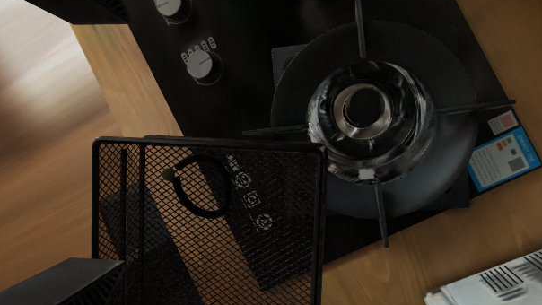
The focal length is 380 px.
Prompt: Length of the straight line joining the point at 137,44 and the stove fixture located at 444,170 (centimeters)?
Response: 45

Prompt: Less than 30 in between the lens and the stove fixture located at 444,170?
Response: yep

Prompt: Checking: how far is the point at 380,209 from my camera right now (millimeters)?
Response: 436

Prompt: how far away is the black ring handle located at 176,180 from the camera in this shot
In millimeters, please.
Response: 224

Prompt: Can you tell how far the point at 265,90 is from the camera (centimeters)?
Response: 52

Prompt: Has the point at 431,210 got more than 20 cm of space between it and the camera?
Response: yep

